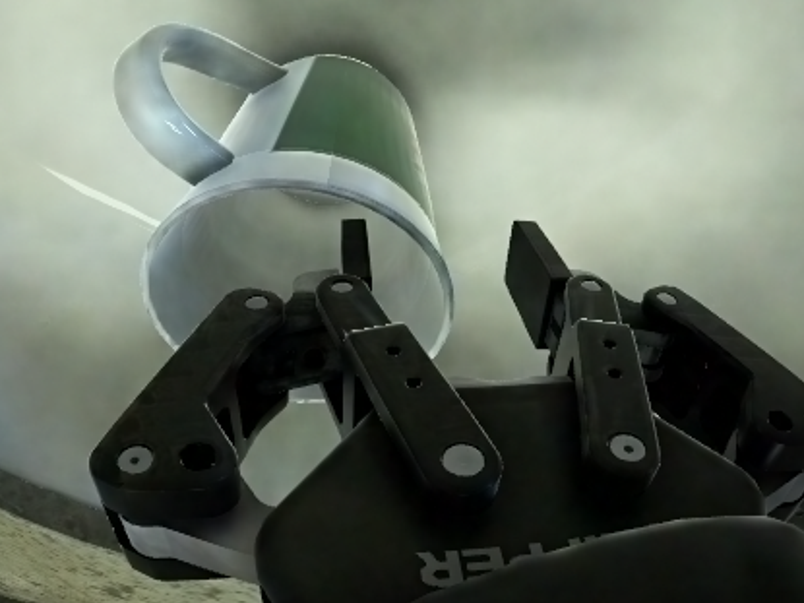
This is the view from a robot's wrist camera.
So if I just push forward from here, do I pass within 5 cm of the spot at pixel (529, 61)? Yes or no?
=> No.
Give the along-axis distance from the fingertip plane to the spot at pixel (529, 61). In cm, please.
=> To be level with the spot at pixel (529, 61), the gripper must still advance 7.8 cm.
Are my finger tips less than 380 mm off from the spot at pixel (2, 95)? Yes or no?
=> Yes.
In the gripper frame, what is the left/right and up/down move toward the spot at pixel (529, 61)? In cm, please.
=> Aligning the claw with the spot at pixel (529, 61) in the end effector's frame takes 5.1 cm right and 4.6 cm up.
